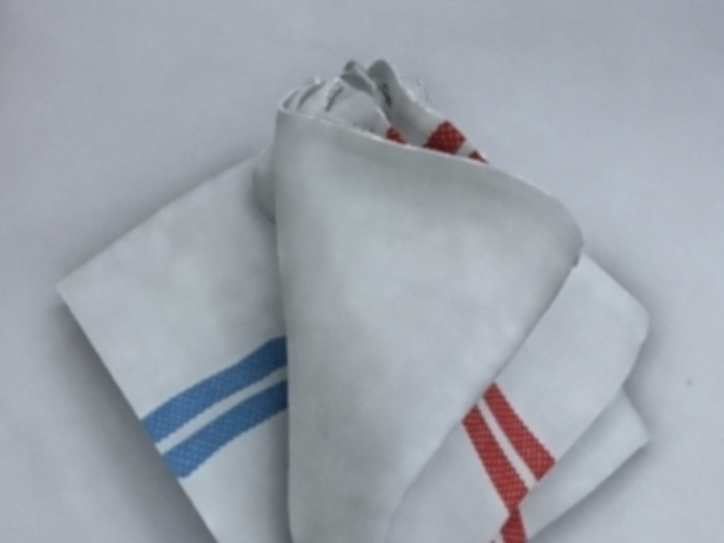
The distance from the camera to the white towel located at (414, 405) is 35 cm.
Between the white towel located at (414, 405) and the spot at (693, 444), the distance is 15 cm.
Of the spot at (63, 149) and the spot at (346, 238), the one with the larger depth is the spot at (63, 149).
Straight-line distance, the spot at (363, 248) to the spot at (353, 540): 8 cm.
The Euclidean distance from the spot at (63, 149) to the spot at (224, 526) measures 18 cm.
